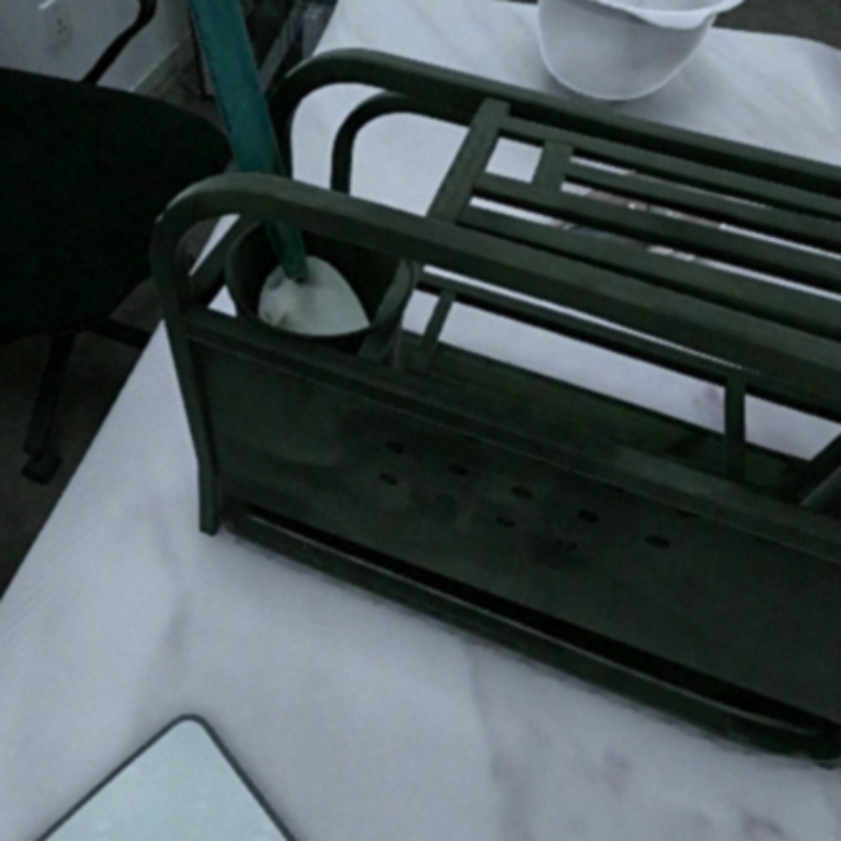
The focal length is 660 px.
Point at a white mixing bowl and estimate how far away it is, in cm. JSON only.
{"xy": [667, 0], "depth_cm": 75.4}
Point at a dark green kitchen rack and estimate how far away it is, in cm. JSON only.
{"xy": [495, 508], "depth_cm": 27.8}
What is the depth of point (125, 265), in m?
0.900
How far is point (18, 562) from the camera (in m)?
1.066
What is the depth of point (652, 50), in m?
0.653
